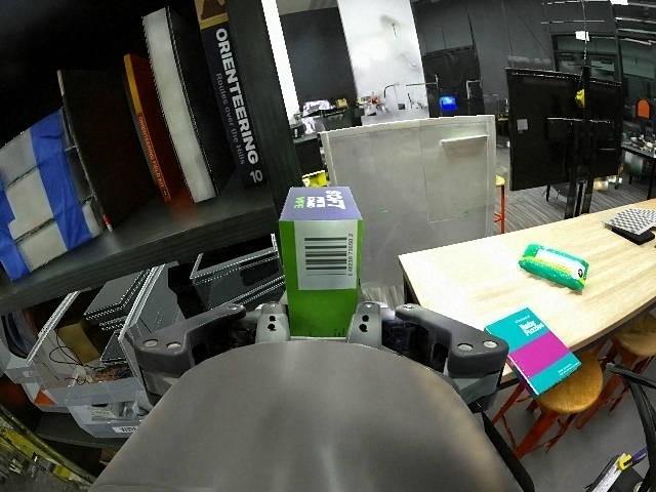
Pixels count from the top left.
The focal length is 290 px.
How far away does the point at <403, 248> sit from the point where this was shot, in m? 1.970 m.
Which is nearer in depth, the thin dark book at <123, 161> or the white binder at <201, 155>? The white binder.
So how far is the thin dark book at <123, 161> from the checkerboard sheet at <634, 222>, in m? 1.808 m.
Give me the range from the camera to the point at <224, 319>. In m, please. 0.117 m.
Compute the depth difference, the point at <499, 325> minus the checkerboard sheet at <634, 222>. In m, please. -0.161 m.
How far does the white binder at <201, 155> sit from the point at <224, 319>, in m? 0.217 m.
